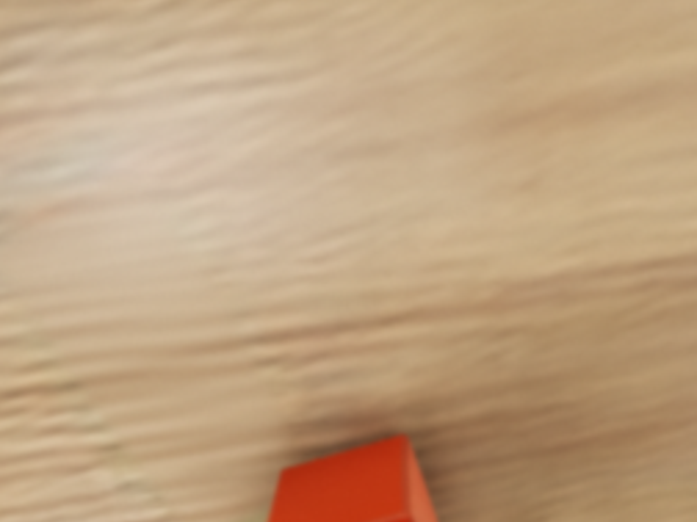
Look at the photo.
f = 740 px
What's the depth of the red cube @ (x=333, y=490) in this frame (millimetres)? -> 144 millimetres.
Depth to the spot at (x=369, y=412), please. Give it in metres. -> 0.16 metres.
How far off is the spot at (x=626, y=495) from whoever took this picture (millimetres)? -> 158 millimetres.
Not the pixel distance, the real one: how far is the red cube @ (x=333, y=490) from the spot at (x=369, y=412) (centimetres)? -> 2 centimetres.
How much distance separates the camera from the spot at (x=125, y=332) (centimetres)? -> 15 centimetres.
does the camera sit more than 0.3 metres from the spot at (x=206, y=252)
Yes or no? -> No.
